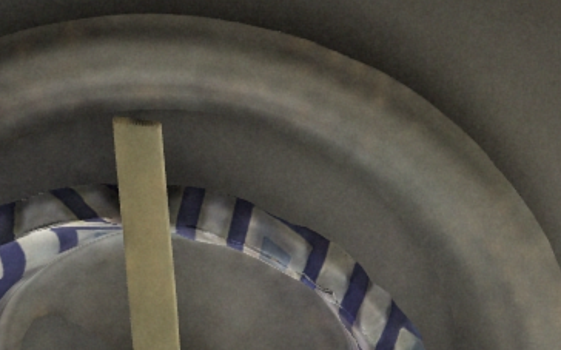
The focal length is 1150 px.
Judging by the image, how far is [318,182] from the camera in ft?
1.013

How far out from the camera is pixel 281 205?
1.026 ft

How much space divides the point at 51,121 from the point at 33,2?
32 millimetres

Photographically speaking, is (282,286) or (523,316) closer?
(523,316)

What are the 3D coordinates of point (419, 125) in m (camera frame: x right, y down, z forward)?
(0.034, -0.012, 0.280)

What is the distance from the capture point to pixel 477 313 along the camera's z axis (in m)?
0.315

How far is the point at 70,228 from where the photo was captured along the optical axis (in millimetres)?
288

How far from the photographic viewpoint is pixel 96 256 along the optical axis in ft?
1.053

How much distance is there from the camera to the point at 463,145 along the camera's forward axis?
0.284 meters

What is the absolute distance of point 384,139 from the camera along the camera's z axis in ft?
0.927

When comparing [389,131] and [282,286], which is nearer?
[389,131]

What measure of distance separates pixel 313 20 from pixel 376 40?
1.7 cm

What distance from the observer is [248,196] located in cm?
31.2

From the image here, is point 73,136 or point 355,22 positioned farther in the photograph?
point 73,136

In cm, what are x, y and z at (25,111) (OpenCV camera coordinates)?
(-6.4, -1.6, 29.4)

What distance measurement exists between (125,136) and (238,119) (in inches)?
2.30

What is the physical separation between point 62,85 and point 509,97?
0.370 ft
